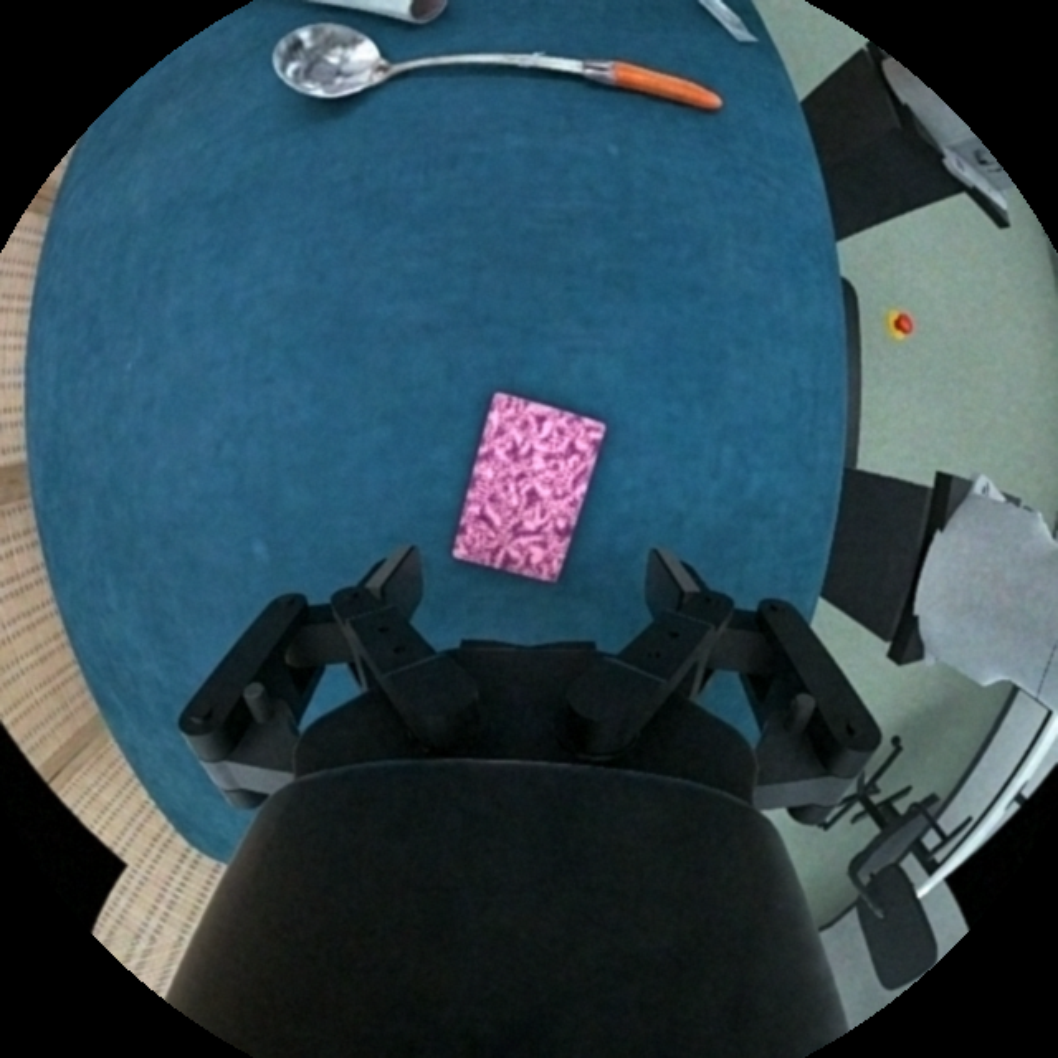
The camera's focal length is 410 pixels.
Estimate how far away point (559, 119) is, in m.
0.15
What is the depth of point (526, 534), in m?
0.21
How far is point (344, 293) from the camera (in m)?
0.18
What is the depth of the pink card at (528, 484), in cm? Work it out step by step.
Physical span ≈ 8.7 cm
Edges: (505, 570), (550, 406)
Span in pixels = √((550 − 505)² + (570 − 406)²) = 170 px
Distance from the camera = focal length × physical span / span in pixels = 410 × 8.7 / 170 = 21.0 cm
